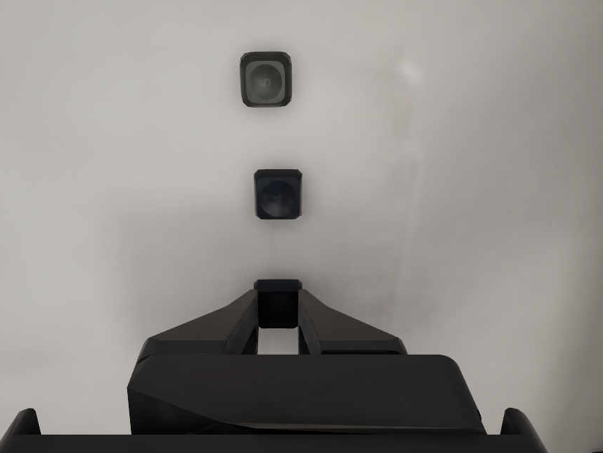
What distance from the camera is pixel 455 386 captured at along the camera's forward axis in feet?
0.361

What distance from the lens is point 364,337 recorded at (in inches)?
4.96

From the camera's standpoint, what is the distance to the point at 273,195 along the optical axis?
198mm

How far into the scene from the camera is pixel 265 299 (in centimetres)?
19.4

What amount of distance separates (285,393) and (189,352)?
0.076ft

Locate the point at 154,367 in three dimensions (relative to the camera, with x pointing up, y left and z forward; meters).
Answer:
(-0.030, 0.031, 0.114)

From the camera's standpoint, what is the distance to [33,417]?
0.339ft

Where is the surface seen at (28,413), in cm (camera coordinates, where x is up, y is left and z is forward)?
(-3.6, 5.2, 10.3)

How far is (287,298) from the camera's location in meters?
0.194

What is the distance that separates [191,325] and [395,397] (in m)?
0.055

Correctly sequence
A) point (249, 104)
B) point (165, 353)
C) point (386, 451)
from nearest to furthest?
point (386, 451), point (165, 353), point (249, 104)

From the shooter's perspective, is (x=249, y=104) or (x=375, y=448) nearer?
(x=375, y=448)

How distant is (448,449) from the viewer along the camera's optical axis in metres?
0.097

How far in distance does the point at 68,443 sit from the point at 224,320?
5.3 cm

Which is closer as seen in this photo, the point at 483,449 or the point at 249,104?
the point at 483,449

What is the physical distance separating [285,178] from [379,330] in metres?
0.079

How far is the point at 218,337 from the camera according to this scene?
0.124 m
